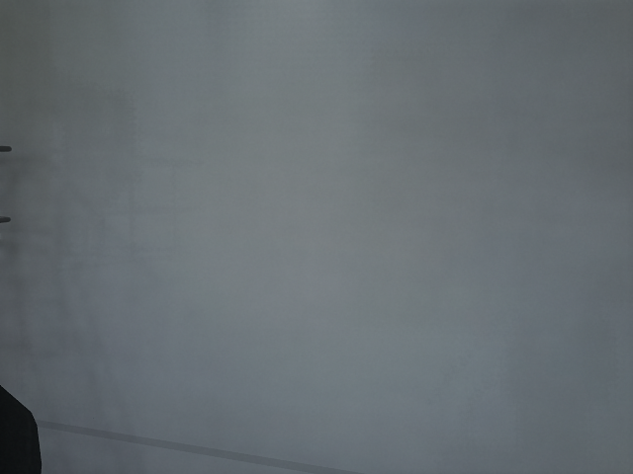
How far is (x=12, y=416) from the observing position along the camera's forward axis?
9.4 centimetres

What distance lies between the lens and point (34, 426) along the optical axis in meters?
0.101

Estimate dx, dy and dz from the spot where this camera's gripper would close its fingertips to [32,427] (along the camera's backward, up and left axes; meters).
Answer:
(-0.001, -0.004, 0.041)

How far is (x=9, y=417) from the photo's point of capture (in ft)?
0.304

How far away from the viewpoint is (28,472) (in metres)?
0.099

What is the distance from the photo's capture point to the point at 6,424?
9.2cm

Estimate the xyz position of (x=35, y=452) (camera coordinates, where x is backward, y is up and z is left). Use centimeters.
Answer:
(-10.1, -3.0, 3.9)

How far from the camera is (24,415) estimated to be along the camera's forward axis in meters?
0.097

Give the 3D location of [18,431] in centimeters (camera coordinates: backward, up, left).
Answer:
(-9.6, -2.5, 3.9)

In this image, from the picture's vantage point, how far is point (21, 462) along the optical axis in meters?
0.097

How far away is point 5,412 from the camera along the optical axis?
0.301 feet

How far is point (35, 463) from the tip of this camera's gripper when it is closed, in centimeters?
4.2

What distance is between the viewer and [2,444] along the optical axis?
91 millimetres

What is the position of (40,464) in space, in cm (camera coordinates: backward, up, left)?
(-10.3, -3.2, 3.9)
